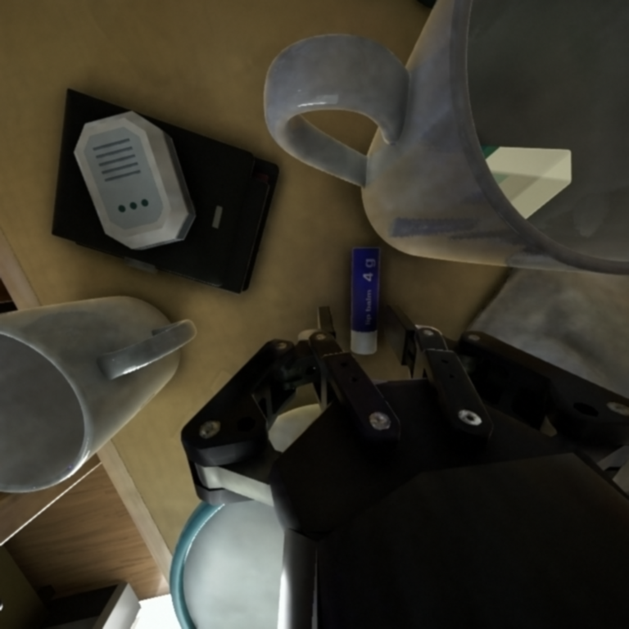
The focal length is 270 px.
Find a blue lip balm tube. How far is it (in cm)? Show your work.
Location: (364, 276)
Endpoints: (364, 324), (366, 247)
Apparent size = sqrt((366 - 364)^2 + (324 - 247)^2) = 77 px
Actual size: about 4.7 cm
Depth = focal length * actual size / apparent size = 270 * 4.7 / 77 = 16.5 cm
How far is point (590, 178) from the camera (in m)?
0.10
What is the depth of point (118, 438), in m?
0.20
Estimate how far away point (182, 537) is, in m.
0.12
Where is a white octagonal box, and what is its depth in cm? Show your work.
Location: (115, 147)
Endpoints: (90, 195), (180, 166)
Apparent size = sqrt((180 - 90)^2 + (195 - 166)^2) = 95 px
Actual size: about 4.5 cm
Depth = focal length * actual size / apparent size = 270 * 4.5 / 95 = 12.8 cm
